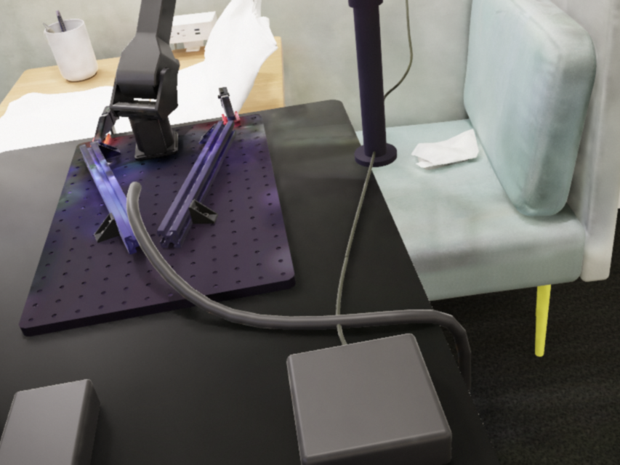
(1) which is nearer, pixel (93, 204) or the white napkin at (445, 155)
a) pixel (93, 204)
b) the white napkin at (445, 155)
Solution: a
(2) how far is the white napkin at (445, 155) from the white mug at (78, 65) in real life
a) 0.9 metres
b) 4.0 metres
c) 8.5 metres
d) 1.9 metres
Solution: a
(3) The white mug at (78, 65) — depth?
a) 1.6 metres
b) 3.4 metres
Solution: a
(4) Depth ordering question: pixel (582, 377) in front of pixel (41, 439) relative to the camera?
a) No
b) Yes
Solution: a
(5) Which one is closer up, pixel (558, 14) or pixel (538, 357)?
a) pixel (538, 357)
b) pixel (558, 14)
Solution: b
(6) Which has the larger distance to the camera, pixel (392, 34) or pixel (208, 374)?
a) pixel (208, 374)
b) pixel (392, 34)
Solution: b
